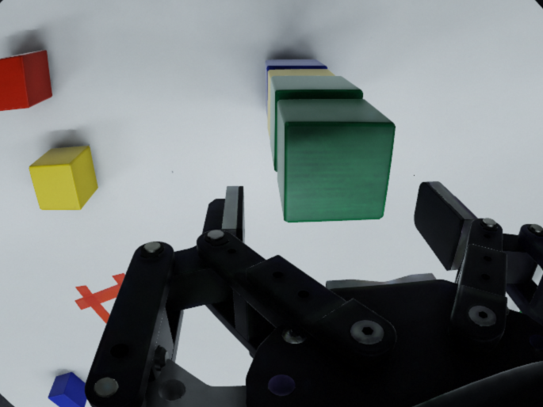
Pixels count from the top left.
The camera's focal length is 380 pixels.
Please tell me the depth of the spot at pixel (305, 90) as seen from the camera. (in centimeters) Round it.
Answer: 20 centimeters
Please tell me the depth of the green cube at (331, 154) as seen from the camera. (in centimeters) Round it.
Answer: 16 centimeters
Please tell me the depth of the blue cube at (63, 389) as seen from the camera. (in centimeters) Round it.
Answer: 50 centimeters
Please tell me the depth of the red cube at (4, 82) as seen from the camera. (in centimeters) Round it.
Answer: 27 centimeters
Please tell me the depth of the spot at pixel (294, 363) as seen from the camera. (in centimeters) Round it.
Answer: 7 centimeters
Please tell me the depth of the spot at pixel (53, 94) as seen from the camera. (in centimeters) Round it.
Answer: 33 centimeters
